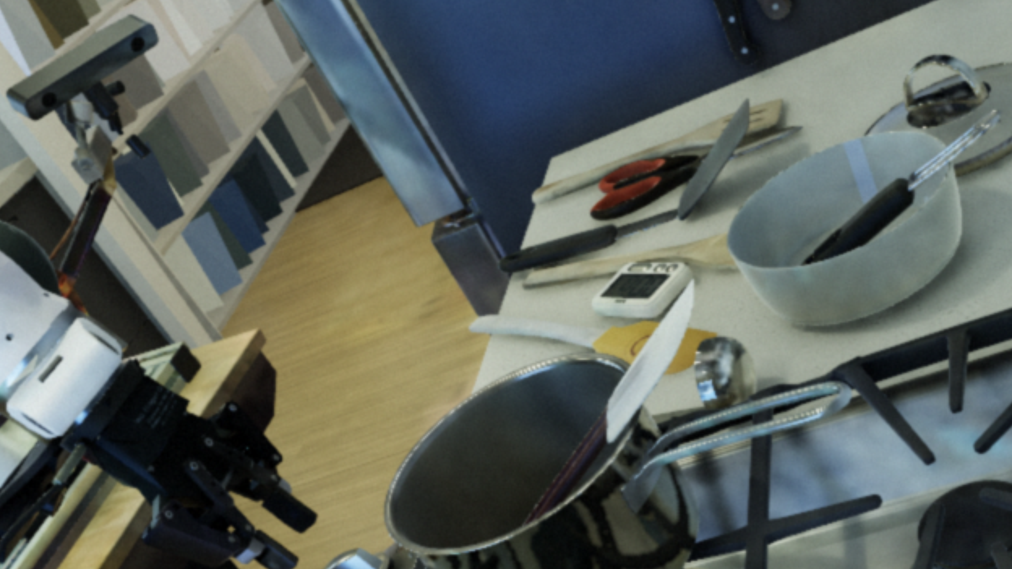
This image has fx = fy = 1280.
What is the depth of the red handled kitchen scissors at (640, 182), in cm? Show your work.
Actual span ≈ 11.4 cm
Edges: (593, 206), (695, 155)
Span in the image = √((695 - 593)² + (206 - 155)²) = 114 px
Distance from the camera = focal length · actual span / span in the image = 1280 · 11.4 / 114 = 128.0 cm
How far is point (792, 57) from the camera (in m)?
1.393
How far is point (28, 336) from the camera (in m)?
0.814
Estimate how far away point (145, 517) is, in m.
1.342
